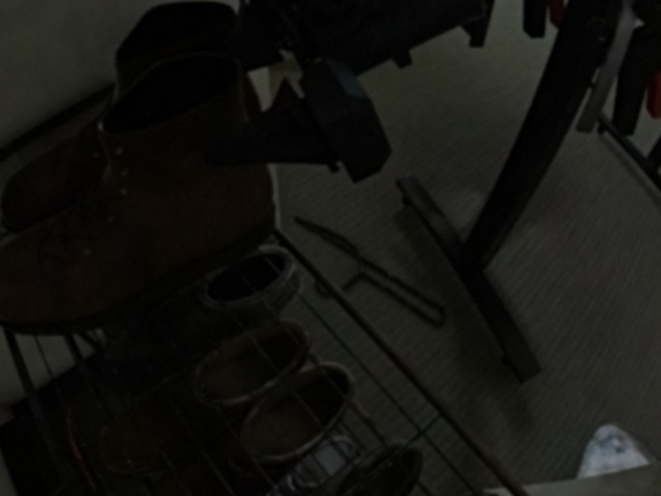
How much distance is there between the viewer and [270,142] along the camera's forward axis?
0.232m

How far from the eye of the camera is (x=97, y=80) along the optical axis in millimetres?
384

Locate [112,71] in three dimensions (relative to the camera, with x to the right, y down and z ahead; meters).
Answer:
(-0.238, -0.202, 0.391)

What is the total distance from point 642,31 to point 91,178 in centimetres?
59.5

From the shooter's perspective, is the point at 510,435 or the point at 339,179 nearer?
the point at 510,435

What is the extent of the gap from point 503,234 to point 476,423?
0.394 metres

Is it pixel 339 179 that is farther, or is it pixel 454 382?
pixel 339 179

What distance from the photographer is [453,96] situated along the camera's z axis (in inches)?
54.72

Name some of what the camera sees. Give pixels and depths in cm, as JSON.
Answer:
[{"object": "shoe rack", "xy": [501, 473], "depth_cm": 28.1}, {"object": "brown boot", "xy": [160, 195], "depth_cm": 26.6}]

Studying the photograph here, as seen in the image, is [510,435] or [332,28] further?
[510,435]

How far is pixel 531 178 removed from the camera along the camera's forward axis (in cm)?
64.6

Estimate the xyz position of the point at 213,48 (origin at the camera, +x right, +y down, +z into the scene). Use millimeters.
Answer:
(-84, -153, 281)

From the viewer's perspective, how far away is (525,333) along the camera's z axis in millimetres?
919

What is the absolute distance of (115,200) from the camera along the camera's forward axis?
264mm

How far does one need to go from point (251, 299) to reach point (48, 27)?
370mm

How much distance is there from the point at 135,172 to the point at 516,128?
138.3 cm

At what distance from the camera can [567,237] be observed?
1.082 metres

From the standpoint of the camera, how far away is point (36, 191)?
335 millimetres
